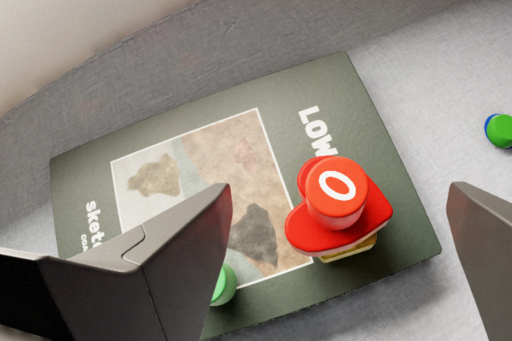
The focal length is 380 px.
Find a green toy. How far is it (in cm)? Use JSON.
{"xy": [504, 131], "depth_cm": 26.7}
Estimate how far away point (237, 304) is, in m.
0.216
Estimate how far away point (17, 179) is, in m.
0.293
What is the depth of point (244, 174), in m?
0.248
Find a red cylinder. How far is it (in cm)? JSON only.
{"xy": [328, 178], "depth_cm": 16.8}
